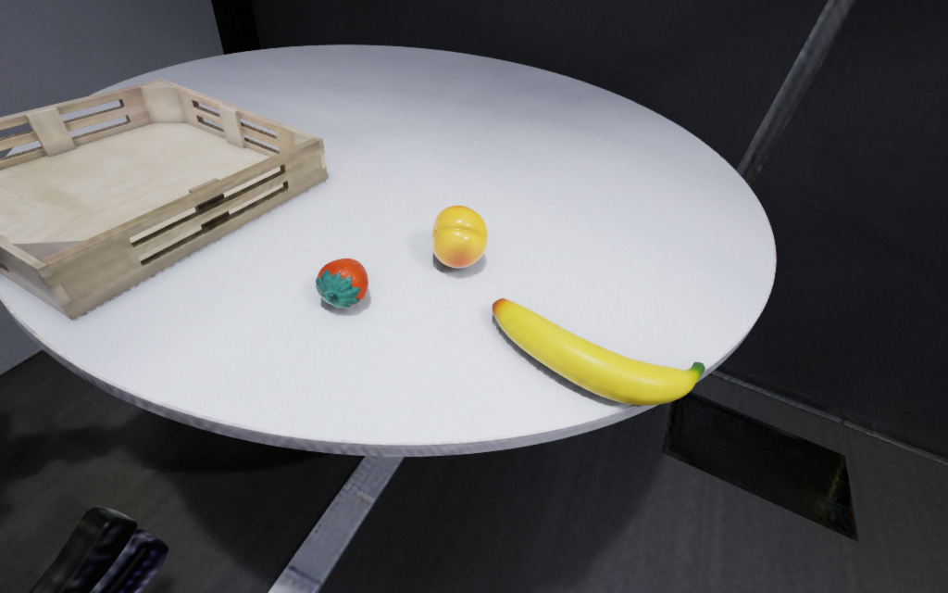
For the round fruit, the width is 6 centimeters.
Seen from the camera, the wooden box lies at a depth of 45 centimeters.
